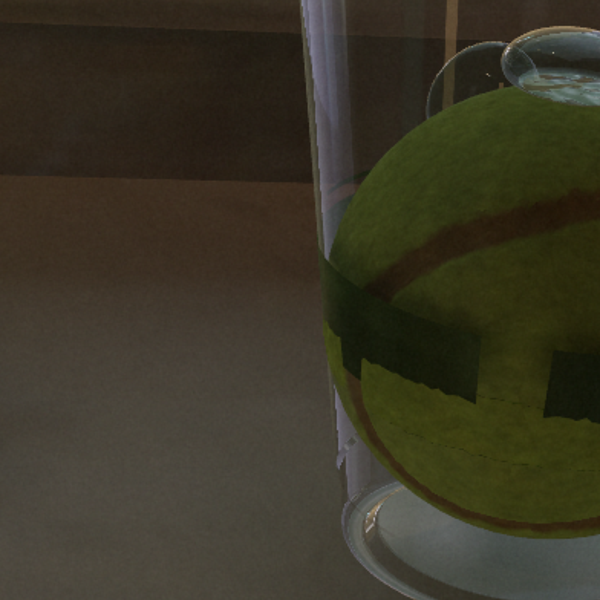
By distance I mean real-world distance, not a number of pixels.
direct distance point column 476, row 400–point column 366, row 358: 18 mm
viewer distance to point column 476, row 400: 352 mm
est. distance point column 65, row 420 to point column 198, row 495: 31 mm
further back: point column 153, row 267 or point column 65, row 420: point column 153, row 267
viewer distance to point column 225, row 429: 423 mm
point column 184, row 398 depth estimate: 432 mm
